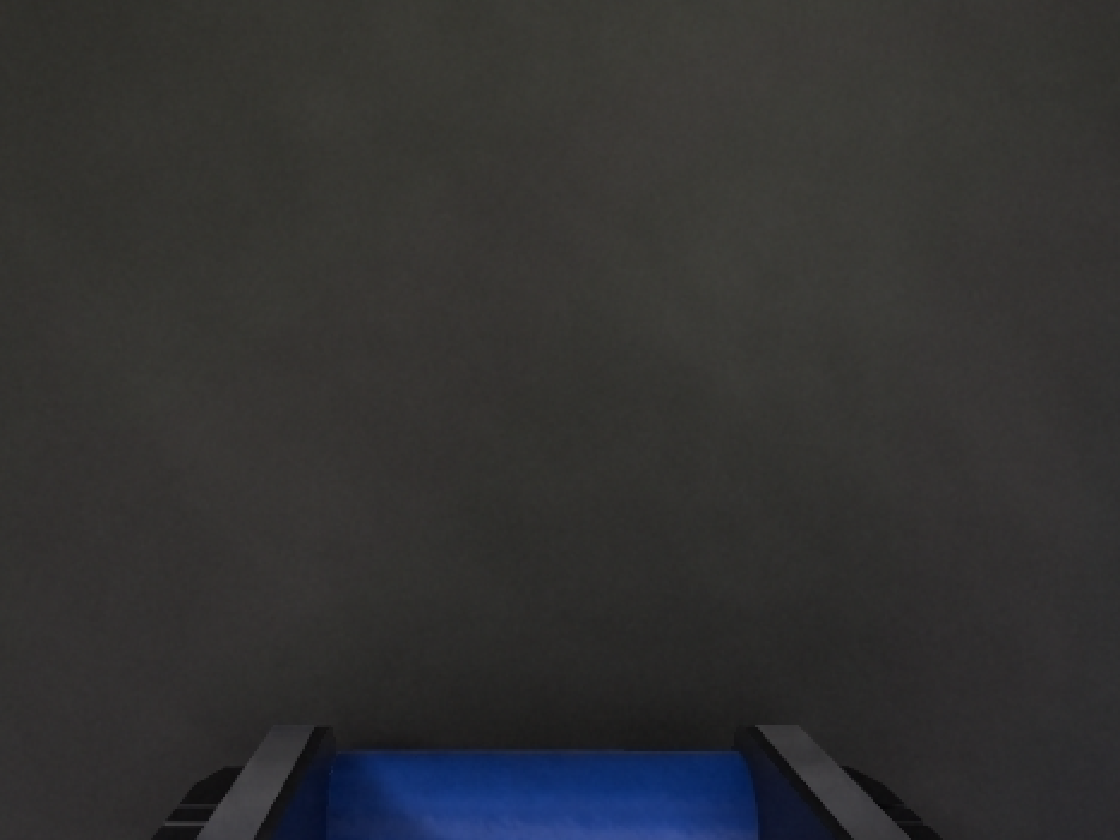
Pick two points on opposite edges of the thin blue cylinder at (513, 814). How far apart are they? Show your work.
Physical size ~ 4.8 cm
Opposite edges: (326, 814), (757, 814)
Apparent size = 757 - 326 = 431 px
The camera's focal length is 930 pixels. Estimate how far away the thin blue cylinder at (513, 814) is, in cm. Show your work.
Distance = focal length * physical size / apparent size = 930 * 4.8 / 431 = 10.4 cm
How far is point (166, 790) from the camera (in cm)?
12.6
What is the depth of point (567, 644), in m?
0.125
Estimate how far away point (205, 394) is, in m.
0.123
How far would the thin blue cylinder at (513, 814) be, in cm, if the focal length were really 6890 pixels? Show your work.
Distance = focal length * physical size / apparent size = 6890 * 4.8 / 431 = 76.7 cm
